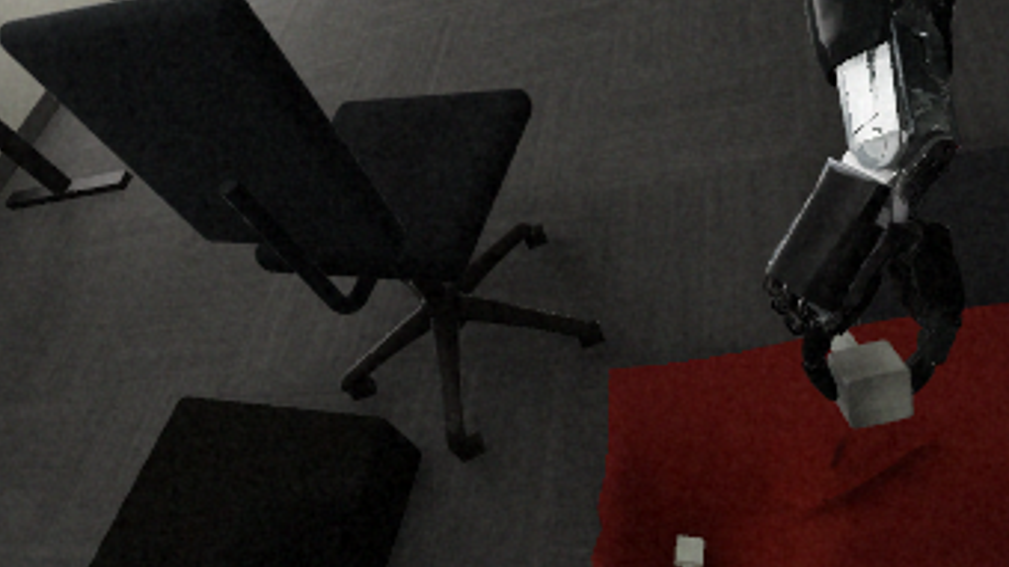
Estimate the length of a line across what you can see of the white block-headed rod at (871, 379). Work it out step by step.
Physical size ≈ 5.6 cm
Edge pixels: (863, 344), (882, 424)
Size in pixels = √((882 − 863)² + (424 − 344)²) = 82 px
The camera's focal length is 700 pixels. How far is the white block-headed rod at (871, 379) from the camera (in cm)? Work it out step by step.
Depth = focal length × physical size ÷ size in pixels = 700 × 5.6 ÷ 82 = 47.8 cm
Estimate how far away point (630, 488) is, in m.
1.219
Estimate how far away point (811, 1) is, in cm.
48.4
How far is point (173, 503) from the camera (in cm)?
153.8
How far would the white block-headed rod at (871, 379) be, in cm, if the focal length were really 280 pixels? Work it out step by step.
Depth = focal length × physical size ÷ size in pixels = 280 × 5.6 ÷ 82 = 19.1 cm
